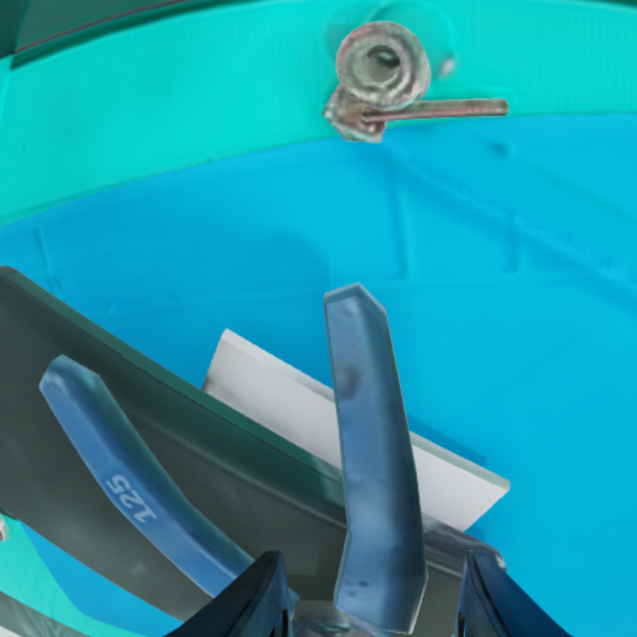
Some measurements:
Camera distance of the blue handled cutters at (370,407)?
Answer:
8.4 cm
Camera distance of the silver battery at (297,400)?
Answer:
10.1 cm
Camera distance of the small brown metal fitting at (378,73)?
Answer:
8.3 cm
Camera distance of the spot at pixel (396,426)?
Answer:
8.5 cm
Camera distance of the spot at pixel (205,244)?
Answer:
11.1 cm
